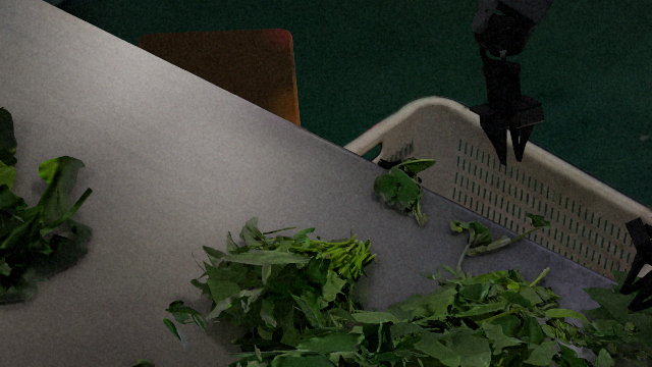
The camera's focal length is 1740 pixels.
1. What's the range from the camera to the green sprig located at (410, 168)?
2.84 m
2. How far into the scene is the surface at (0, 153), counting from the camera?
2.81 m
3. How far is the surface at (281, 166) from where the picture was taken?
2.84 m
